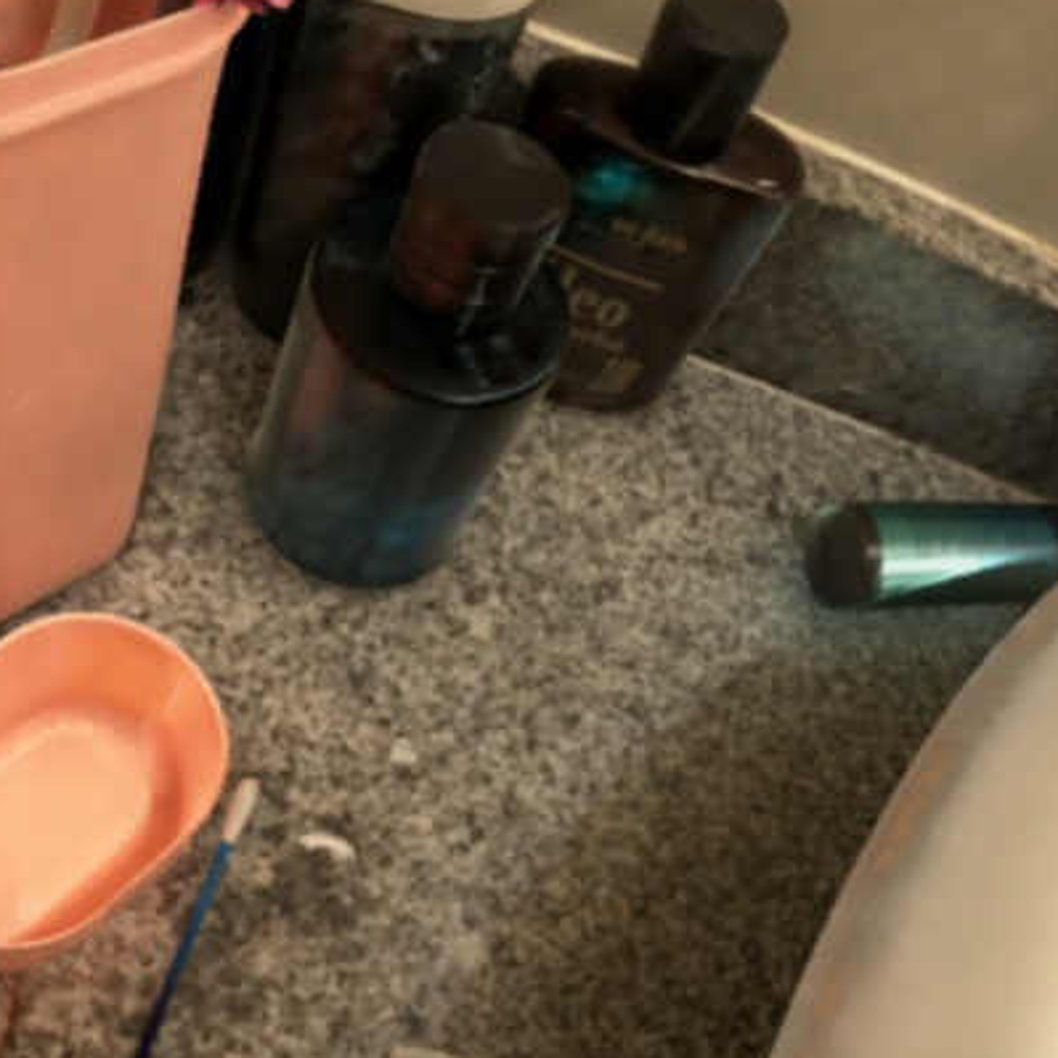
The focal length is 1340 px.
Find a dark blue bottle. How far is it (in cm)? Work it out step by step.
Location: (404, 460)
Edge pixels: (282, 350), (506, 453)
Apparent size = √((506 - 282)² + (453 - 350)²) = 247 px
Actual size ≈ 4.8 cm
Depth = focal length × actual size / apparent size = 1340 × 4.8 / 247 = 26.0 cm
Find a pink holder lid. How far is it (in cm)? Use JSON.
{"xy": [78, 796], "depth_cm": 25.9}
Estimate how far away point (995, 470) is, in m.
0.36
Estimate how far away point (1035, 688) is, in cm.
17.3
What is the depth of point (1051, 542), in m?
0.32
